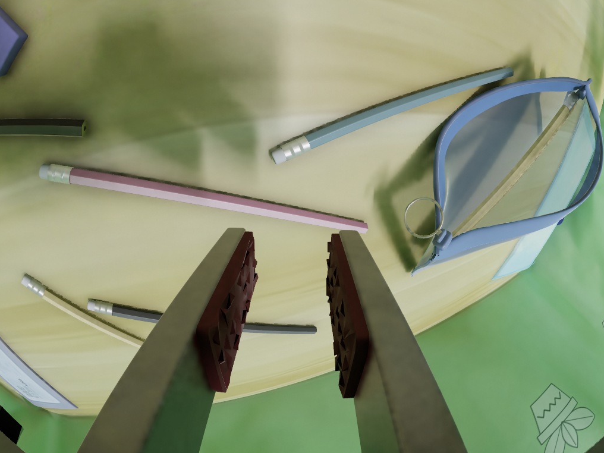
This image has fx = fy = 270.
<question>Which one is farther, camera-wise: the light blue folder at pixel (524,251) or the dark grey pencil at pixel (118,309)? Tell me briefly.</question>
<answer>Looks like the light blue folder.</answer>
<question>Need depth of the pink pencil at pixel (109,181) from the camera. Tell me briefly.</question>
<answer>Maybe 96mm.</answer>
<question>What distance is the wooden pencil at pixel (476,216) from the camera at? Tell me briefly.</question>
<answer>About 167mm from the camera.</answer>
